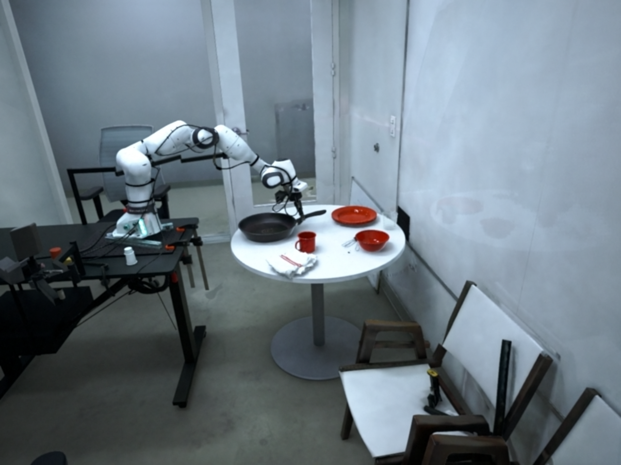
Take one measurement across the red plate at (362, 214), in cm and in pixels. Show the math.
True size ≈ 25.7 cm
Edge pixels: (331, 214), (376, 214)
Size in pixels = 376 − 331 = 45 px
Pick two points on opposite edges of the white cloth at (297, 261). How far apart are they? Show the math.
True size ≈ 17.6 cm
Edge pixels: (274, 269), (311, 257)
Size in pixels = √((311 − 274)² + (269 − 257)²) = 39 px
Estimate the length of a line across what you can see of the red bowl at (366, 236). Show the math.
True size ≈ 14.4 cm
Edge pixels: (357, 240), (387, 240)
Size in pixels = 387 − 357 = 30 px
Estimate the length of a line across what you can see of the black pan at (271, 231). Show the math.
True size ≈ 30.0 cm
Edge pixels: (238, 227), (294, 227)
Size in pixels = 294 − 238 = 56 px
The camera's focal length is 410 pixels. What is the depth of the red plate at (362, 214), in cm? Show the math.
Distance = focal length × true size / size in pixels = 410 × 25.7 / 45 = 234.2 cm
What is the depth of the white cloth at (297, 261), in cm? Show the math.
Distance = focal length × true size / size in pixels = 410 × 17.6 / 39 = 185.0 cm
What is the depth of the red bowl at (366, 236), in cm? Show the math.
Distance = focal length × true size / size in pixels = 410 × 14.4 / 30 = 196.8 cm
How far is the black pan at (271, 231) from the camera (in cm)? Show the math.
Distance = focal length × true size / size in pixels = 410 × 30.0 / 56 = 219.6 cm
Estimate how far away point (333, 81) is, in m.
3.489
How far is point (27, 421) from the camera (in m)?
2.059
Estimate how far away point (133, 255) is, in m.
1.799
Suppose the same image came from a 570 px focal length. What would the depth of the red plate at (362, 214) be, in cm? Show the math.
Distance = focal length × true size / size in pixels = 570 × 25.7 / 45 = 325.5 cm
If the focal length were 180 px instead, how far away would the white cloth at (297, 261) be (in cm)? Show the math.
Distance = focal length × true size / size in pixels = 180 × 17.6 / 39 = 81.2 cm
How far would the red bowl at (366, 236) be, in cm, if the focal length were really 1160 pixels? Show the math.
Distance = focal length × true size / size in pixels = 1160 × 14.4 / 30 = 556.8 cm
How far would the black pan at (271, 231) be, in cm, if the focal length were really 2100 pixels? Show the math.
Distance = focal length × true size / size in pixels = 2100 × 30.0 / 56 = 1125.0 cm
